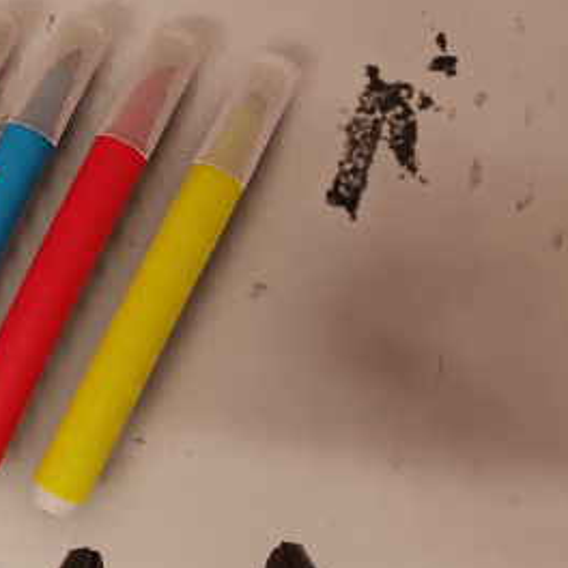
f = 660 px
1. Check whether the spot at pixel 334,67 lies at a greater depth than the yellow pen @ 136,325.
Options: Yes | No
Yes
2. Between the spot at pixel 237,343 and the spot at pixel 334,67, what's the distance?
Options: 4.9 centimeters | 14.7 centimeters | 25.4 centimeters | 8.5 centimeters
8.5 centimeters
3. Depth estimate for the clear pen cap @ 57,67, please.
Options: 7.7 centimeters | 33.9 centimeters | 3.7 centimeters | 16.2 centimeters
16.2 centimeters
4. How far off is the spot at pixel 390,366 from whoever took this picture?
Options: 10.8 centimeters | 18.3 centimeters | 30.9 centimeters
18.3 centimeters
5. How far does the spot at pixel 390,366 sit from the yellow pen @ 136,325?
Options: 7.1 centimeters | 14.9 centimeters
7.1 centimeters
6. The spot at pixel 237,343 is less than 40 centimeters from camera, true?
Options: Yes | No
Yes
